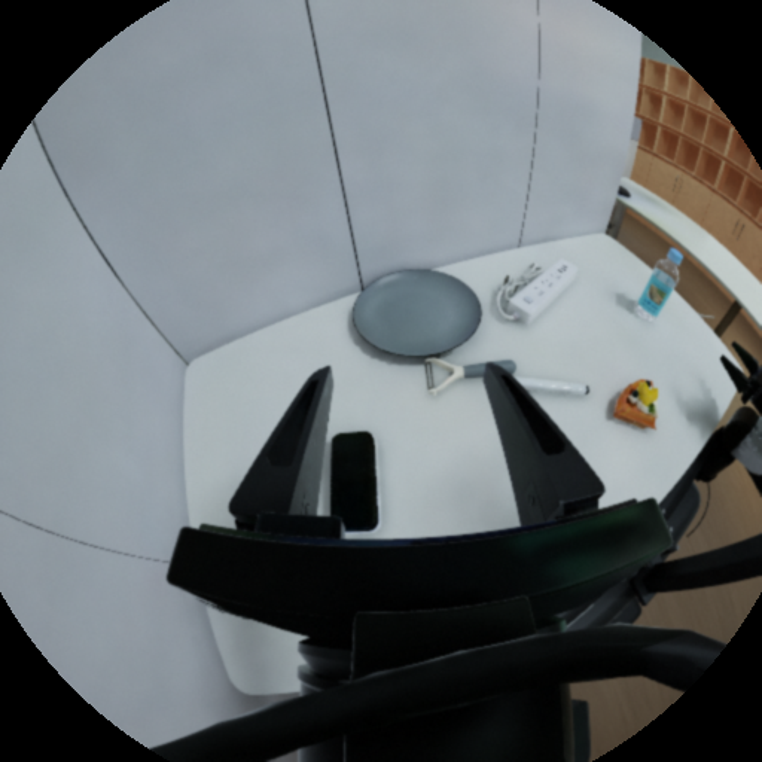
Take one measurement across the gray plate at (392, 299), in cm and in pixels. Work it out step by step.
Physical span ≈ 22.4 cm
Edge pixels: (353, 313), (481, 313)
Span in pixels = 481 − 353 = 128 px
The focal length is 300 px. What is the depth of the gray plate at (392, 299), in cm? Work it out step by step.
Depth = focal length × physical span ÷ span in pixels = 300 × 22.4 ÷ 128 = 52.5 cm
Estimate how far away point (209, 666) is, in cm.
20.6
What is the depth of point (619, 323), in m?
0.47
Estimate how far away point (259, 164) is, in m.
0.33
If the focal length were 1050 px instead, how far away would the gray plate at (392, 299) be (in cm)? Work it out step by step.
Depth = focal length × physical span ÷ span in pixels = 1050 × 22.4 ÷ 128 = 183.8 cm
